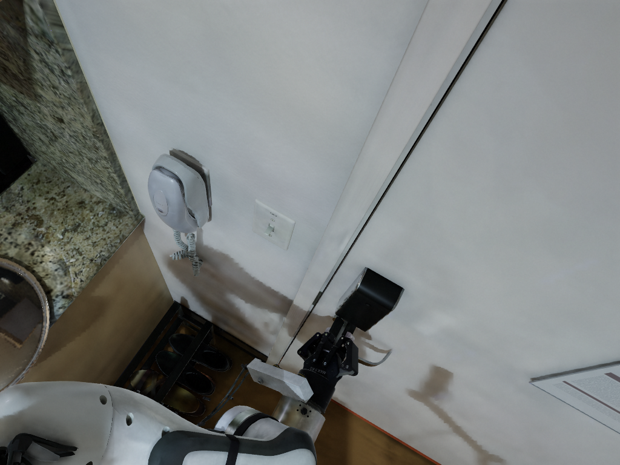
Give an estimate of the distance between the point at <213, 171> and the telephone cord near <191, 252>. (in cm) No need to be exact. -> Just about 33 cm.
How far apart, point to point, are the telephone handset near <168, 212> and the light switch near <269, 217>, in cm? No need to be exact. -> About 15 cm apart.
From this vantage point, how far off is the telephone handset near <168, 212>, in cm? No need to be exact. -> It's roughly 69 cm from the lens.
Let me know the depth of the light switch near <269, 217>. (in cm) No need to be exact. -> I'd estimate 71 cm.
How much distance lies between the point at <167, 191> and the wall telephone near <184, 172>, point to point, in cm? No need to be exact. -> It comes to 4 cm.
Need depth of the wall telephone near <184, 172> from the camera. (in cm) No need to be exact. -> That's 65 cm.
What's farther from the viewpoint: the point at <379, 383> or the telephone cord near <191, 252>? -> The point at <379, 383> lies farther out.
